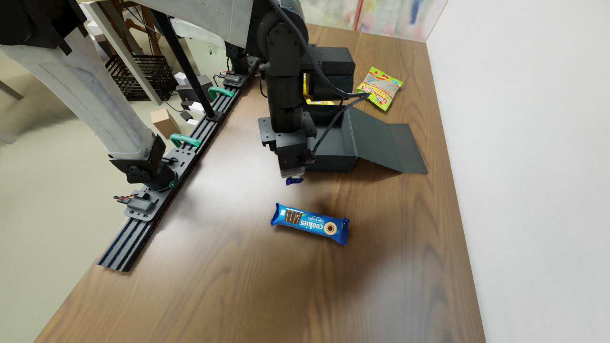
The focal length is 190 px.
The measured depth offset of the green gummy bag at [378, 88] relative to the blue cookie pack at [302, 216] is 10.9 inches.
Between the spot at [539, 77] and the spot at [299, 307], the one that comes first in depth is the spot at [299, 307].
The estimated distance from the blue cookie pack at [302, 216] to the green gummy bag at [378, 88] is 22.6 inches.
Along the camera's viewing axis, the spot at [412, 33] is 45.5 inches out.
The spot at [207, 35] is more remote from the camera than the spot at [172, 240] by 7.8 inches.
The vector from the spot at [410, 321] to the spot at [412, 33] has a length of 56.9 inches.
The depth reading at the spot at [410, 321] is 15.1 inches.
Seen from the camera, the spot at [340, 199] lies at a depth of 20.2 inches.
